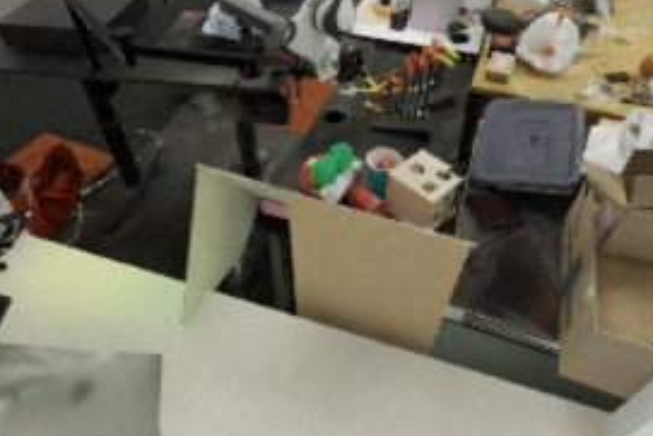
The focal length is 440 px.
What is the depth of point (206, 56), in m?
0.965
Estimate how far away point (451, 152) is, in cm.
141.4
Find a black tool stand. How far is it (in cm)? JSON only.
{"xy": [415, 131], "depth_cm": 144.5}
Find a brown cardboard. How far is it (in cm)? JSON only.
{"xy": [389, 280], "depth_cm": 85.4}
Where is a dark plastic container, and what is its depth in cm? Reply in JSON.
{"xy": [519, 150], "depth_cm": 122.4}
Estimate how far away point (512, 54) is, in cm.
176.2
